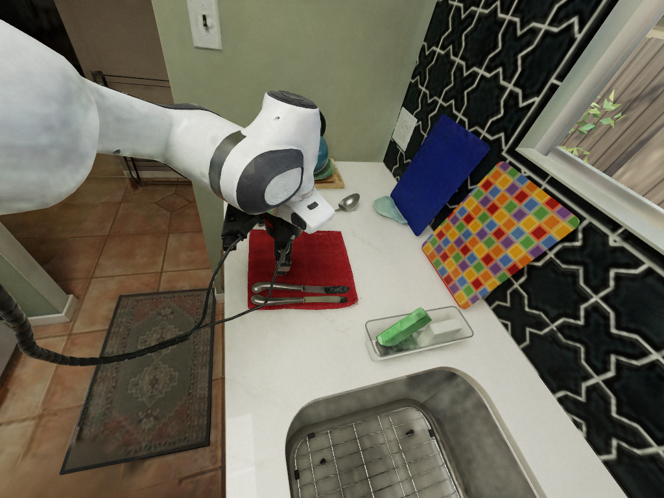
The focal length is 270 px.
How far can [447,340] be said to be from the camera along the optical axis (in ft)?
1.96

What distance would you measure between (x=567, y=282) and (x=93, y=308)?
1967 millimetres

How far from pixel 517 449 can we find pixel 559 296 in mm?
303

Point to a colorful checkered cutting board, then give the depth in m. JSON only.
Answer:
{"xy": [503, 220], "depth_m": 0.627}

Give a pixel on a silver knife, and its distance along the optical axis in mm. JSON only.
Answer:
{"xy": [312, 298], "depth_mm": 632}

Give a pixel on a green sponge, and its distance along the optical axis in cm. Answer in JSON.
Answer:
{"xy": [384, 338], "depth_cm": 49.7}

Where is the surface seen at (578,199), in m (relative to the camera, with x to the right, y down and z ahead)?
(0.464, -0.093, 0.510)

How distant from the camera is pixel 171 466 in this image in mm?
1069

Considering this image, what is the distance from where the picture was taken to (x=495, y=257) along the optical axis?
2.075 ft

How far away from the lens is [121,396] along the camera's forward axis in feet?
3.91

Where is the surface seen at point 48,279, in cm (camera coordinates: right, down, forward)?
(-133.1, 14.5, 127.3)

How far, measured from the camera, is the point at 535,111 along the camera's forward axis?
57.1 cm

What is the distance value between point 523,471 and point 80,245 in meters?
2.30

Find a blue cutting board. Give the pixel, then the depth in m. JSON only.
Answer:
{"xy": [458, 151], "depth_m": 0.759}

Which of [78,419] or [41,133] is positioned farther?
[78,419]

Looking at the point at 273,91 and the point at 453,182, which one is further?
the point at 453,182

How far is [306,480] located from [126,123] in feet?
2.39

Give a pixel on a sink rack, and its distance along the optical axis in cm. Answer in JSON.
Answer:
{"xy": [310, 436], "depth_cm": 62.9}

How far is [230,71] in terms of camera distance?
807mm

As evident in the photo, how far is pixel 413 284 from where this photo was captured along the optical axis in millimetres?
724

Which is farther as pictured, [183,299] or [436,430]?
[183,299]

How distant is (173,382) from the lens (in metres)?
1.26
